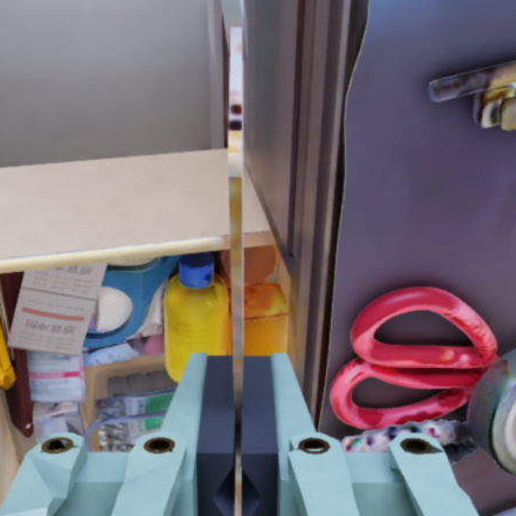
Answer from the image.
Input: How far must you still advance to be level with the red scissors at column 446, row 369?
Output: 0.161 m
Input: Which way should the end effector shift to line up with the red scissors at column 446, row 369, left or right?
Output: Right
